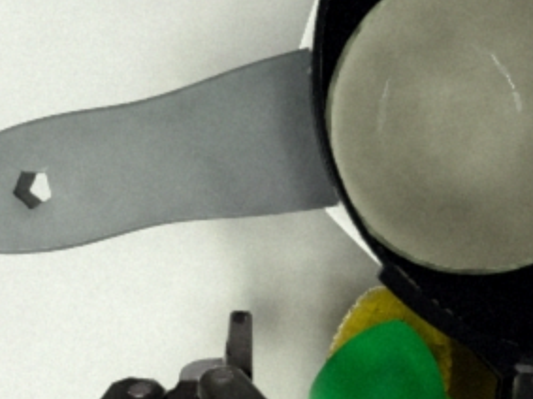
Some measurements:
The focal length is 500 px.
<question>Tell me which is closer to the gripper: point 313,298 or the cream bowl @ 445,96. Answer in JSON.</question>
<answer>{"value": "point 313,298"}</answer>
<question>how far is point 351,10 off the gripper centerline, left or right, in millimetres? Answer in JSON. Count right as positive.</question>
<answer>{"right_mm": 3}</answer>
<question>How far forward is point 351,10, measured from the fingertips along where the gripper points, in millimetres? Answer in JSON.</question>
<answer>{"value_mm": 21}</answer>
